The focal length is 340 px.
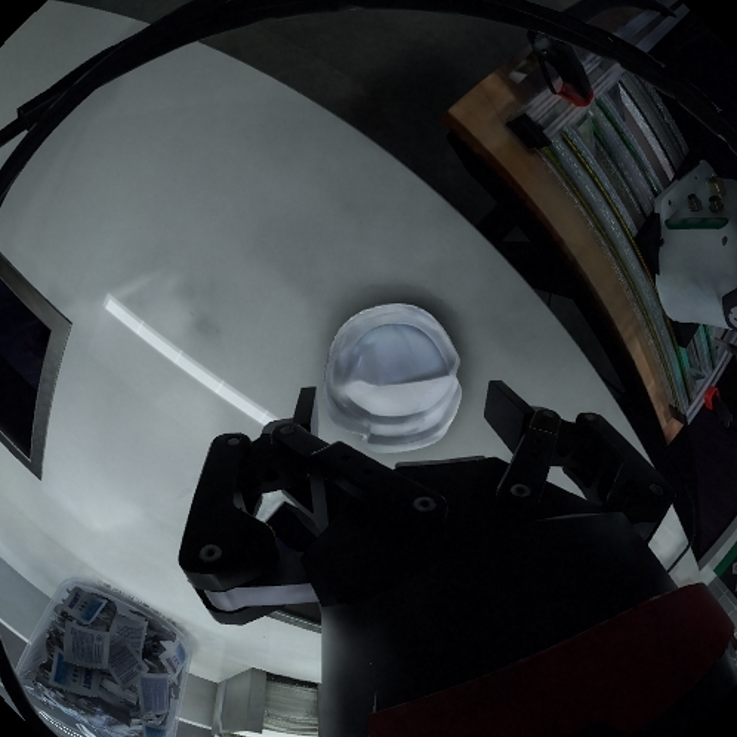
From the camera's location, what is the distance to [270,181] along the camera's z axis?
0.157 metres

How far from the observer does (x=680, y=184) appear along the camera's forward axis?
21.4 cm

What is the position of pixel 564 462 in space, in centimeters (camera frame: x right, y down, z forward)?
(8.1, 3.9, 11.9)

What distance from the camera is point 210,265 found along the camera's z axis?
169mm

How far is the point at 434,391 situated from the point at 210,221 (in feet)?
0.531

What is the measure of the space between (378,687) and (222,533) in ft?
0.165

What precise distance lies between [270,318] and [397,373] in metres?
0.078

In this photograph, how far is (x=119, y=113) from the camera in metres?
0.125

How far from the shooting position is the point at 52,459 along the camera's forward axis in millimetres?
199

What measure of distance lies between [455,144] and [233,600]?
396 mm

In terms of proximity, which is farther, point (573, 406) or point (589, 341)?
point (589, 341)

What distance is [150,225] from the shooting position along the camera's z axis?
15.6 centimetres

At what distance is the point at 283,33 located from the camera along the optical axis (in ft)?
2.264

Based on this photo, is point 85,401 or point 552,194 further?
point 552,194

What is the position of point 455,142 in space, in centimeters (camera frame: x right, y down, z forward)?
(9.2, -23.9, 29.3)

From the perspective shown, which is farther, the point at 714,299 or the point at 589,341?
the point at 589,341

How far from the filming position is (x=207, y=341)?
18.3 cm
